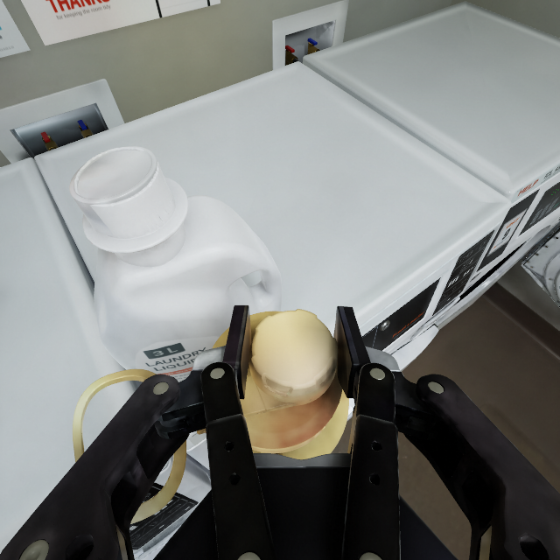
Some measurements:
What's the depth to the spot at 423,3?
114.6 centimetres.
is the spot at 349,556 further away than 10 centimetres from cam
No.
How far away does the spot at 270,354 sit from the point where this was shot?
14.2 centimetres.
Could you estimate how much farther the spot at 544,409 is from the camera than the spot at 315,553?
140.1 centimetres.
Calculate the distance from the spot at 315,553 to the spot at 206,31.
101.8 centimetres.
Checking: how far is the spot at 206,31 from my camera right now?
80.7 centimetres.
